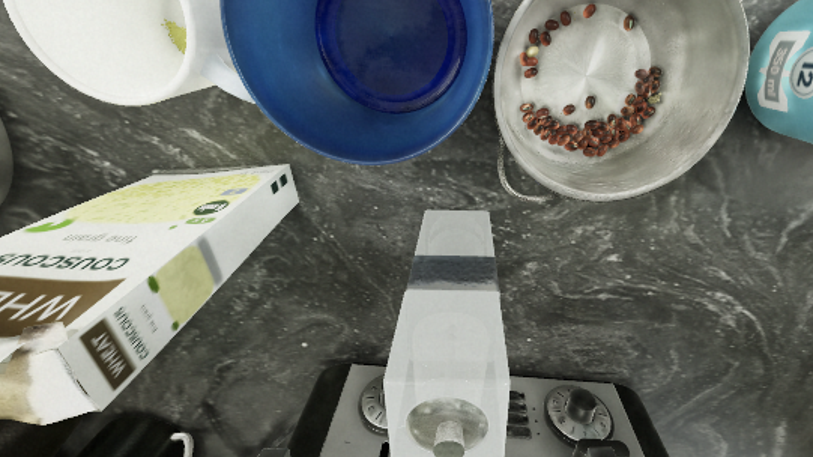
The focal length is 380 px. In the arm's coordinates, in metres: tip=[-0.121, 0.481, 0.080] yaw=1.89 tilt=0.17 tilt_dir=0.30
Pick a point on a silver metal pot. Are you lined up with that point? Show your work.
Silver metal pot: pixel (701, 72)
Going straight down, the gripper lands at: (444, 395)
Gap right in the image ≈ 0.138 m
Gap up in the image ≈ 0.102 m
Image right, in the arm's axes = (cos(yaw), sin(yaw)) = (cos(1.89), sin(1.89)) = (-0.314, 0.949)
Image up, in the arm's axes = (-sin(yaw), cos(yaw)) = (-0.949, -0.314)
Move = gap right * image right + gap up * image up = 0.138 * (-0.314, 0.949) + 0.102 * (-0.949, -0.314) = (-0.140, 0.099) m
Goal = tip + move = (-0.121, 0.481) + (-0.140, 0.099) = (-0.261, 0.580) m
Length of the move = sqrt((-0.140)^2 + 0.099^2) = 0.171 m
Lined up (within 0.02 m)? 0.171 >= 0.02, so no
